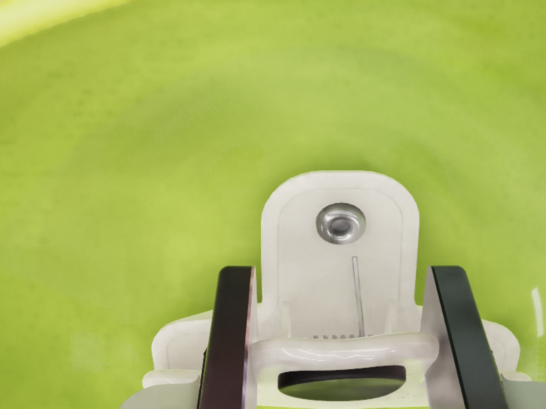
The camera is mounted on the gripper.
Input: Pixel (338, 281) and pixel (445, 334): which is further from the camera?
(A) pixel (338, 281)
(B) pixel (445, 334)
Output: (A) pixel (338, 281)
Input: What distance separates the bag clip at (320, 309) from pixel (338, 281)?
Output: 9 mm
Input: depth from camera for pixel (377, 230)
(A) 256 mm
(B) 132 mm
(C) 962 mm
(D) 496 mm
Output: (B) 132 mm
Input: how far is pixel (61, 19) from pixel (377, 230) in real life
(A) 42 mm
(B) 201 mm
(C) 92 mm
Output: (C) 92 mm
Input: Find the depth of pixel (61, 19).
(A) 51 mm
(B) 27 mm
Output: (A) 51 mm
